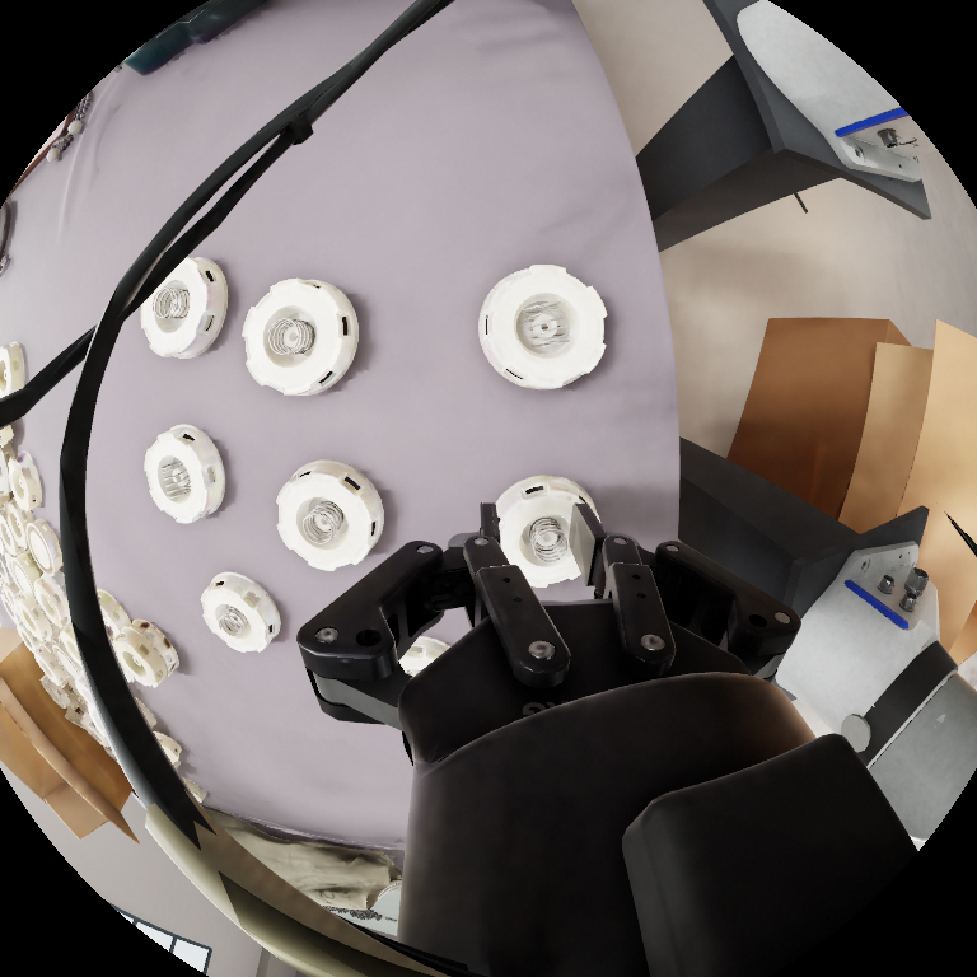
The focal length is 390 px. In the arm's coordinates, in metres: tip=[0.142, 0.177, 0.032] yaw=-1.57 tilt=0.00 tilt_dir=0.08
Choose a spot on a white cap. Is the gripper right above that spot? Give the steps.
White cap: pixel (342, 349)
Going straight down, the gripper lands at: (525, 500)
Error right in the image ≈ -0.095 m
Error up in the image ≈ 0.076 m
Image right, in the arm's axes = (cos(yaw), sin(yaw)) = (cos(-1.57), sin(-1.57)) = (0.001, -1.000)
Image up, in the arm's axes = (-sin(yaw), cos(yaw)) = (1.000, 0.001)
Move = error right * image right + error up * image up = -0.095 * (0.001, -1.000) + 0.076 * (1.000, 0.001) = (0.076, 0.095) m
New position = tip + move = (0.142, 0.177) + (0.076, 0.095) = (0.218, 0.272) m
Distance to move = sqrt(0.076^2 + 0.095^2) = 0.122 m
Lined up (within 0.02 m)? 0.122 >= 0.02, so no
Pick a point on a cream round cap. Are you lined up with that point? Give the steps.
Cream round cap: pixel (152, 660)
Going straight down, the gripper lands at: (525, 500)
Error right in the image ≈ -0.319 m
Error up in the image ≈ -0.167 m
Image right, in the arm's axes = (cos(yaw), sin(yaw)) = (cos(-1.57), sin(-1.57)) = (0.001, -1.000)
Image up, in the arm's axes = (-sin(yaw), cos(yaw)) = (1.000, 0.001)
Move = error right * image right + error up * image up = -0.319 * (0.001, -1.000) + (-0.167) * (1.000, 0.001) = (-0.167, 0.319) m
New position = tip + move = (0.142, 0.177) + (-0.167, 0.319) = (-0.025, 0.496) m
Distance to move = sqrt((-0.167)^2 + 0.319^2) = 0.360 m
Lined up (within 0.02 m)? 0.360 >= 0.02, so no
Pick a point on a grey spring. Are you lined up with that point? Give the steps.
Grey spring: pixel (274, 325)
Going straight down, the gripper lands at: (525, 500)
Error right in the image ≈ -0.130 m
Error up in the image ≈ 0.091 m
Image right, in the arm's axes = (cos(yaw), sin(yaw)) = (cos(-1.57), sin(-1.57)) = (0.001, -1.000)
Image up, in the arm's axes = (-sin(yaw), cos(yaw)) = (1.000, 0.001)
Move = error right * image right + error up * image up = -0.130 * (0.001, -1.000) + 0.091 * (1.000, 0.001) = (0.091, 0.130) m
New position = tip + move = (0.142, 0.177) + (0.091, 0.130) = (0.233, 0.307) m
Distance to move = sqrt(0.091^2 + 0.130^2) = 0.159 m
Lined up (within 0.02 m)? 0.159 >= 0.02, so no
